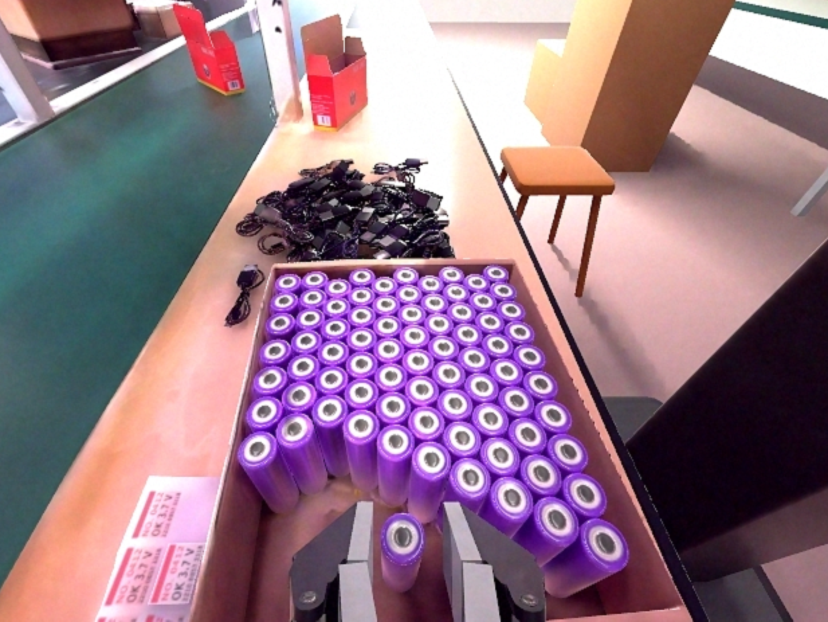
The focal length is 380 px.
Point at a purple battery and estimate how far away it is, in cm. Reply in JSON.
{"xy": [395, 542], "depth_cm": 14.9}
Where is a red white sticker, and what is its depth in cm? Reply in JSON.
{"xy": [180, 566], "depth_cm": 19.7}
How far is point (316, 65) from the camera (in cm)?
57.5
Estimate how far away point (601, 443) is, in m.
0.180
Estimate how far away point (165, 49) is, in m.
1.072
